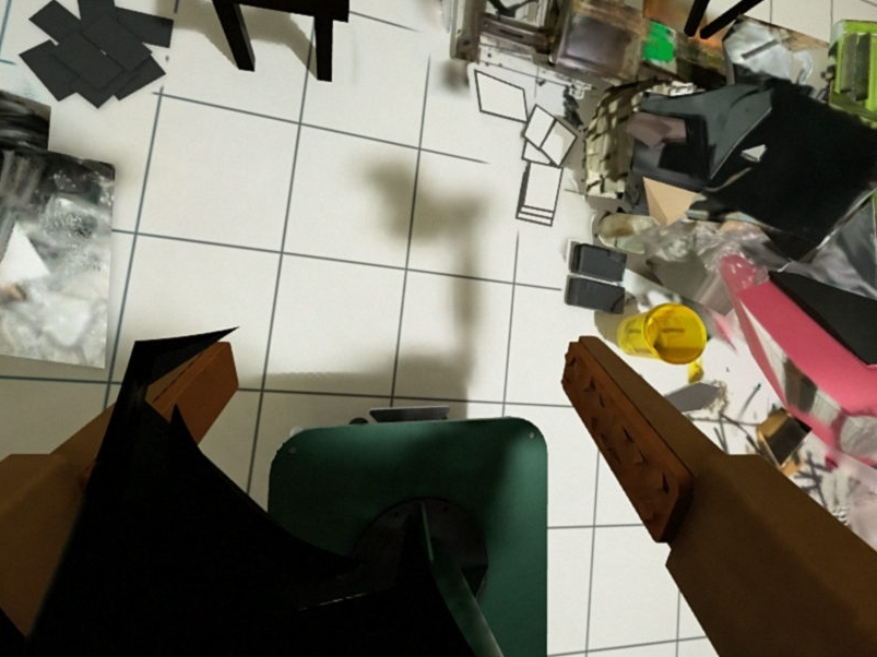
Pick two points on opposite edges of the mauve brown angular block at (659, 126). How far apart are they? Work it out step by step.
True span ≈ 13.9 cm
Endpoints: (626, 131), (684, 123)
Span in the image = sqrt((684 - 626)^2 + (131 - 123)^2) = 59 px
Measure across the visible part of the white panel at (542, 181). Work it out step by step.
True span ≈ 13.5 cm
Endpoints: (537, 210), (546, 163)
Span in the image = sqrt((546 - 537)^2 + (210 - 163)^2) = 48 px
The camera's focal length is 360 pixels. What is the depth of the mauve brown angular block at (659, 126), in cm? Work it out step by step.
Distance = focal length * true span / span in the image = 360 * 13.9 / 59 = 84.8 cm
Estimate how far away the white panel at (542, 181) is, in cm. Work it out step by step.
Distance = focal length * true span / span in the image = 360 * 13.5 / 48 = 101.2 cm
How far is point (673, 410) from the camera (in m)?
0.057
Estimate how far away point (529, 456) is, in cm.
68.2
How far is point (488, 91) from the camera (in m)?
0.978
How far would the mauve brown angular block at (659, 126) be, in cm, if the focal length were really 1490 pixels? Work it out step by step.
Distance = focal length * true span / span in the image = 1490 * 13.9 / 59 = 351.0 cm
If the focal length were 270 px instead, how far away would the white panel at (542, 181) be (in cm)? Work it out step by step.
Distance = focal length * true span / span in the image = 270 * 13.5 / 48 = 75.9 cm
